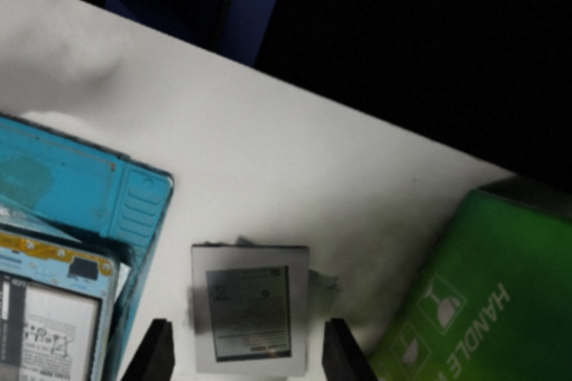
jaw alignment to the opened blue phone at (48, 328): left: 110 mm and up: 1 mm
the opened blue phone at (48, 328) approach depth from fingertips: 9 mm
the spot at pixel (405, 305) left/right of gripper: right
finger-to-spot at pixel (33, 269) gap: 118 mm
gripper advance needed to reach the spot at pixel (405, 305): 21 mm
